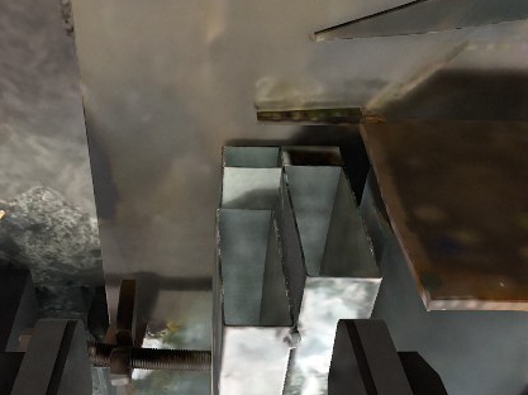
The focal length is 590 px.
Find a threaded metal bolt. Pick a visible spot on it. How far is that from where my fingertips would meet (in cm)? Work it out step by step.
Where the fingertips would meet: pixel (210, 375), depth ≈ 10.1 cm
Threaded metal bolt: pixel (157, 356), depth ≈ 41.1 cm
Ahead = object depth - fingertip depth = 41.1 - 10.1 = 31.0 cm
Right of the fingertips ≈ -3.3 cm
Down from the fingertips ≈ 7.5 cm
Distance = sqrt(ahead^2 + right^2 + down^2) = sqrt(31.0^2 + (-3.3)^2 + 7.5^2) = 32.1 cm
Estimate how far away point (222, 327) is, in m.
0.309
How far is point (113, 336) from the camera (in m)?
0.474
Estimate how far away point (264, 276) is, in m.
0.417
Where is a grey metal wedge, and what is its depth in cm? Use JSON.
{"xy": [503, 3], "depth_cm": 31.6}
